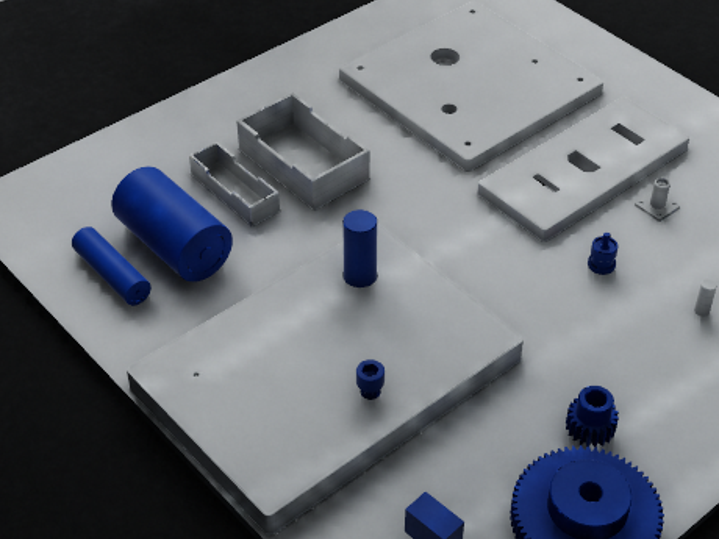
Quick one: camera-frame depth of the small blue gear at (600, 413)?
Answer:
The depth is 55.5 centimeters.
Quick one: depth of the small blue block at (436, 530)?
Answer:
The depth is 50.6 centimeters.
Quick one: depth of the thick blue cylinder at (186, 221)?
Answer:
The depth is 62.3 centimeters.
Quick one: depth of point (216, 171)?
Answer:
The depth is 69.9 centimeters.
